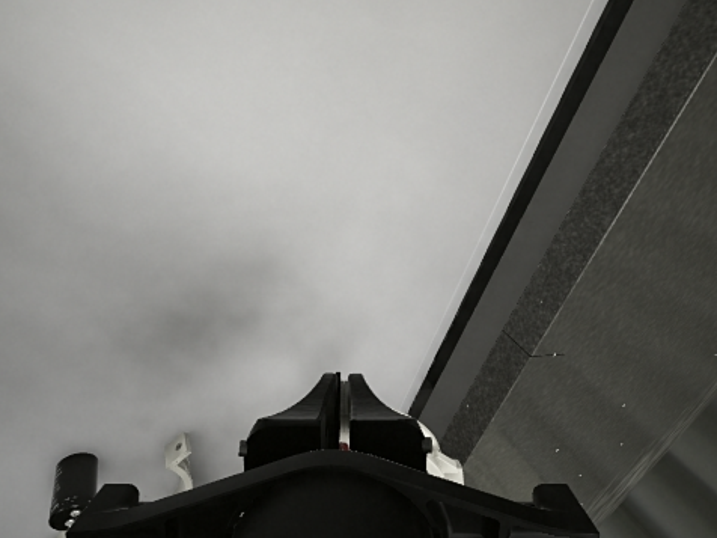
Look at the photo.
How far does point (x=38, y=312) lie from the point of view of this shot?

approximately 26.3 cm

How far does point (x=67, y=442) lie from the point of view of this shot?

approximately 32.1 cm

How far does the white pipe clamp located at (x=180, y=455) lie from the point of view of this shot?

approximately 35.0 cm

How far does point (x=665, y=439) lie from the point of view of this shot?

approximately 65.6 cm

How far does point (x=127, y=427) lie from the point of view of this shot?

approximately 33.8 cm

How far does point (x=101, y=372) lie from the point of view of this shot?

approximately 30.3 cm

